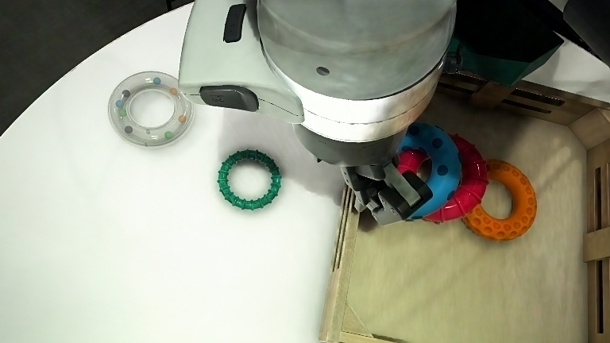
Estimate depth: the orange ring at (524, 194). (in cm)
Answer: about 53.4 cm
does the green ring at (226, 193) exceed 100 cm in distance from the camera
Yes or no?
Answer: no
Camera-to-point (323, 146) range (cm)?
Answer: about 29.0 cm
